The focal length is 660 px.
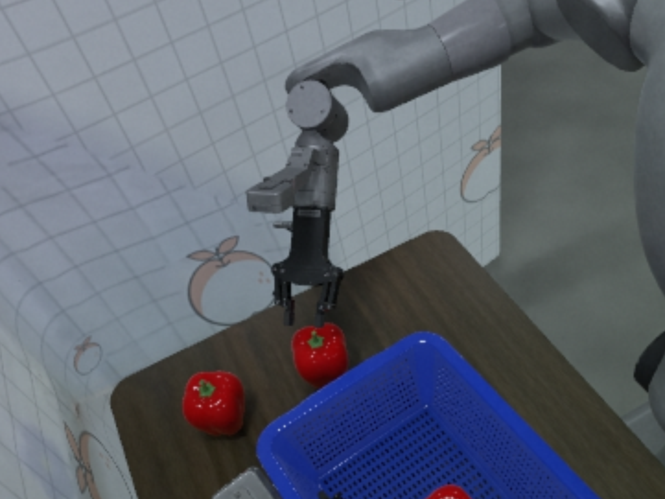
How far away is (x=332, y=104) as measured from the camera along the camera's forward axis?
0.82 metres

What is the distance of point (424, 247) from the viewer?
1.08 metres

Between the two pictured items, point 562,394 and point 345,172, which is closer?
point 562,394

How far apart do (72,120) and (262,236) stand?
42.0cm

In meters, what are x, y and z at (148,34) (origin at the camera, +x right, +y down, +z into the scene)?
(-0.256, -0.299, 0.983)

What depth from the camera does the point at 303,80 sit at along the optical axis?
0.84 metres

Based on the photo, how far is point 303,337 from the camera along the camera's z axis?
34.93 inches

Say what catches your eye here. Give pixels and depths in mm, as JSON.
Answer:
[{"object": "red pepper", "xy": [216, 391], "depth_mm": 857}]

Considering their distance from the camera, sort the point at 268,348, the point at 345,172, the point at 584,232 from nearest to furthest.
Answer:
the point at 268,348 → the point at 345,172 → the point at 584,232

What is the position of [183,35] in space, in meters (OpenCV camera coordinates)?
(-0.213, -0.307, 1.011)

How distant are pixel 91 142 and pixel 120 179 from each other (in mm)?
76

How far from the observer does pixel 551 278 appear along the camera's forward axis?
6.284ft

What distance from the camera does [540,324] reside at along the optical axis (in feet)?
5.94

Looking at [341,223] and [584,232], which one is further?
[584,232]

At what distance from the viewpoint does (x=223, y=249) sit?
125.8cm

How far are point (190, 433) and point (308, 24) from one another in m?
0.67

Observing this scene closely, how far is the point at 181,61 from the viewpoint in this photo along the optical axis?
1030 millimetres

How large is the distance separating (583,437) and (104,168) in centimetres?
79.8
